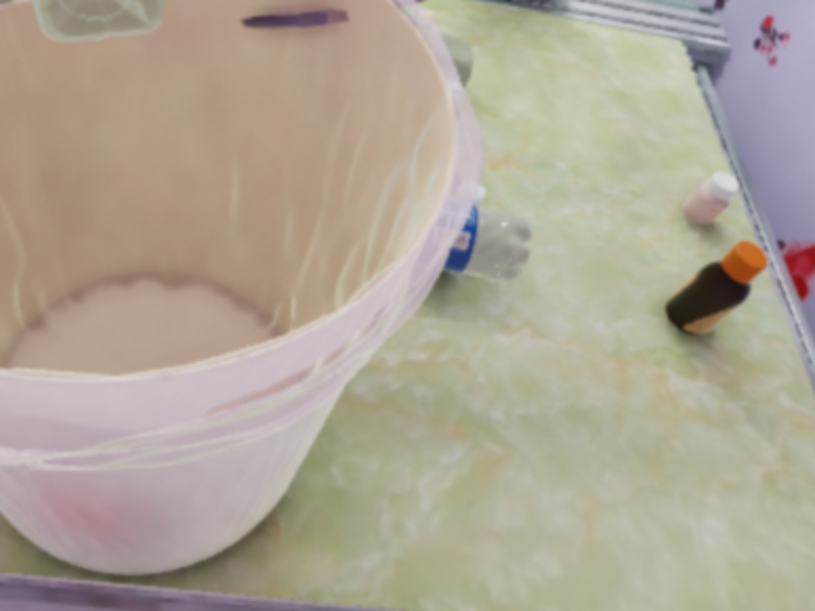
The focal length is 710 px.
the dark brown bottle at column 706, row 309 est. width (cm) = 4.2
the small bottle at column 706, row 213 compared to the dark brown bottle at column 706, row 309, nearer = dark brown bottle
